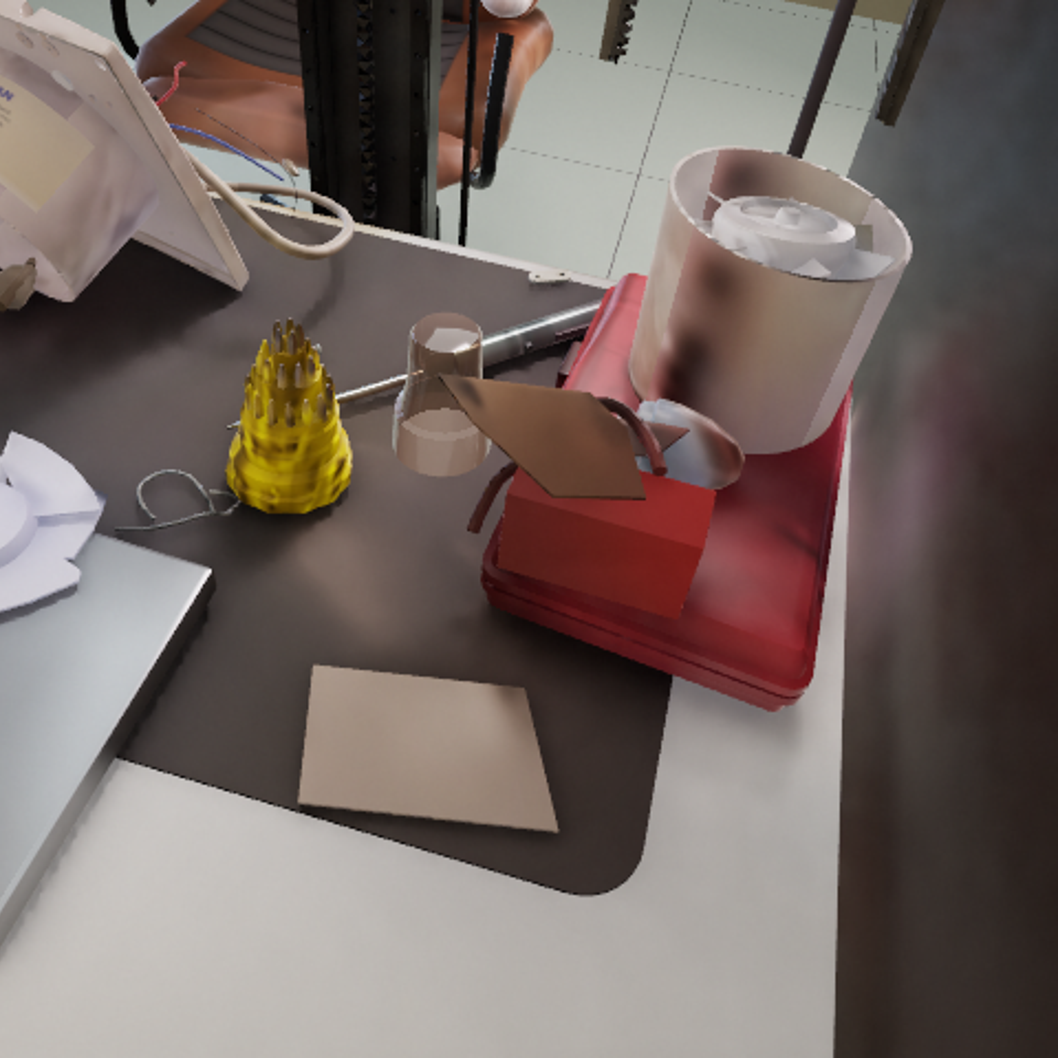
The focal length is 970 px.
<question>Find the distance between the white cylinder @ column 790, row 300 and the white fan housing @ column 14, row 157.</question>
<answer>33.5 cm</answer>
<question>What's the distance to the white fan housing from the camera position?</question>
<answer>42.3 cm</answer>
<question>How long is it, the flat beige sheet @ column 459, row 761?</question>
<answer>8.6 cm</answer>
<question>how wide the yellow ribbed cone is?</question>
<answer>4.3 cm</answer>
